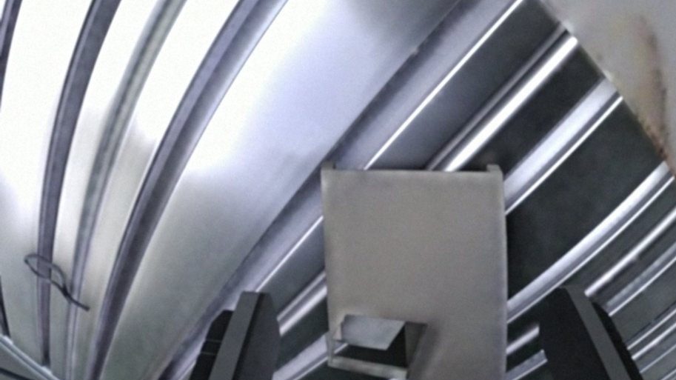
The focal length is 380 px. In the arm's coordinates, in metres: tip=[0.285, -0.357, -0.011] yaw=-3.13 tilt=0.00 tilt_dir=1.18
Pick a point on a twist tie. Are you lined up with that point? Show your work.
Twist tie: pixel (65, 292)
Where the gripper would land: (408, 245)
Offset right in the picture ≈ -0.151 m
Offset up in the picture ≈ -0.025 m
Picture right, in the arm's axes = (cos(yaw), sin(yaw)) = (cos(-3.13), sin(-3.13)) = (-1.000, -0.012)
Picture up, in the arm's axes = (-sin(yaw), cos(yaw)) = (0.012, -1.000)
Move = offset right × picture right + offset up × picture up = -0.151 × (-1.000, -0.012) + (-0.025) × (0.012, -1.000) = (0.151, 0.027) m
New position = tip + move = (0.285, -0.357) + (0.151, 0.027) = (0.436, -0.330) m
Distance to move = √(0.151² + 0.027²) = 0.153 m
Lined up (within 0.02 m)? 0.153 ≥ 0.02, so no
